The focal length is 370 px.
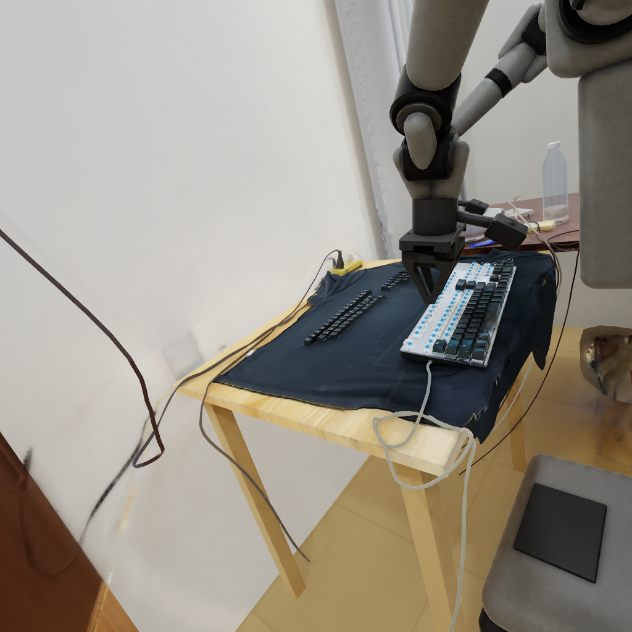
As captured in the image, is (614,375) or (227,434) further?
(614,375)

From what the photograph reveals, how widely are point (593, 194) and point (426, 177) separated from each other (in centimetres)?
23.6

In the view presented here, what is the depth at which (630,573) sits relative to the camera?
730 mm

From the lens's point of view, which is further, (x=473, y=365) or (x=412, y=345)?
(x=412, y=345)

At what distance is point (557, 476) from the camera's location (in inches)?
37.75

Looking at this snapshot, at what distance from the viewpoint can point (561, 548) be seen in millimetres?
797

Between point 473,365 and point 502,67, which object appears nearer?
point 473,365

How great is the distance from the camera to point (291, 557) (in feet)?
3.337

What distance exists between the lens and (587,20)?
15.34 inches

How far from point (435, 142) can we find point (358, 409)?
1.192 feet

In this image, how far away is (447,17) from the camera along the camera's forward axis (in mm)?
283

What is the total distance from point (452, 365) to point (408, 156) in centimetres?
32.5

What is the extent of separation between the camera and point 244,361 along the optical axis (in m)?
0.803

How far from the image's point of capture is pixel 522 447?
1180mm

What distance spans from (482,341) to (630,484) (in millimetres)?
692

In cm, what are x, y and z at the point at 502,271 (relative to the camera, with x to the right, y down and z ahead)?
(41.2, -9.9, 81.7)

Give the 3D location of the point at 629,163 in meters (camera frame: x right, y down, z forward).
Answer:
(0.375, -0.182, 0.444)
